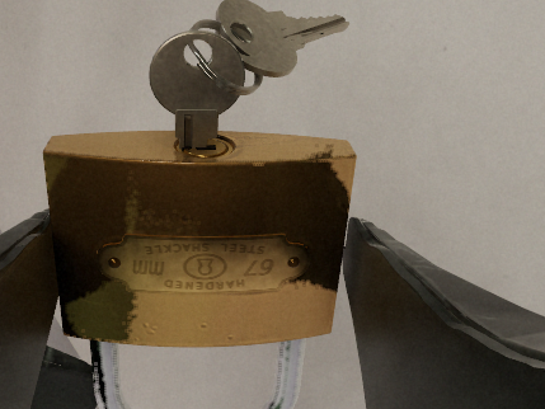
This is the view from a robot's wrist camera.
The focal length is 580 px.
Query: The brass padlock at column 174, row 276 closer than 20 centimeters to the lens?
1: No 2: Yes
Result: 2
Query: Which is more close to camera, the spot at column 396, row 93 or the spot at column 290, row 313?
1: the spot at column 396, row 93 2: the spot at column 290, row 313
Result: 2
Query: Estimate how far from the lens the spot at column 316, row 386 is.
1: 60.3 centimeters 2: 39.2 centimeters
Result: 2
